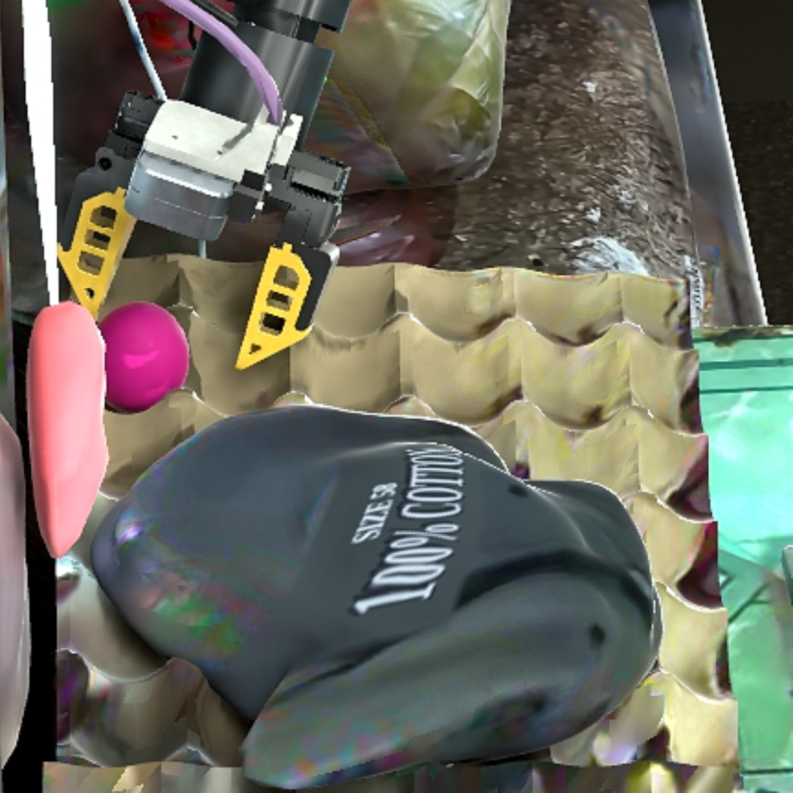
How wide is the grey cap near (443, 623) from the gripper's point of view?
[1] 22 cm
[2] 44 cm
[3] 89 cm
[1]
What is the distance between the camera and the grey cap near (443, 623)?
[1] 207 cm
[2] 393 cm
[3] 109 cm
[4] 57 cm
[1]
